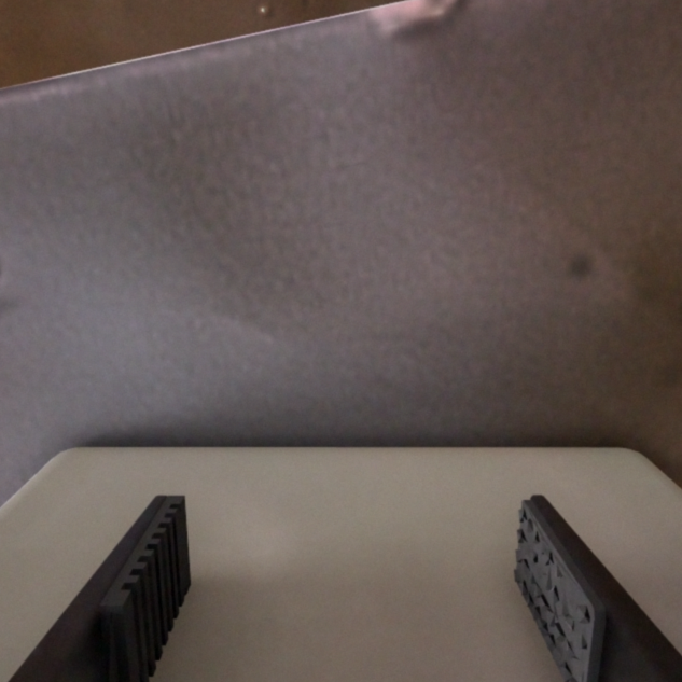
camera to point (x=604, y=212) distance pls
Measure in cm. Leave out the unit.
18.6

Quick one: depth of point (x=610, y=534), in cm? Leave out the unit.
15.4

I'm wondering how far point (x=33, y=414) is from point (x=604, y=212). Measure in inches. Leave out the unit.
8.6

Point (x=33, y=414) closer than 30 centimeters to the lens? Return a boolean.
True

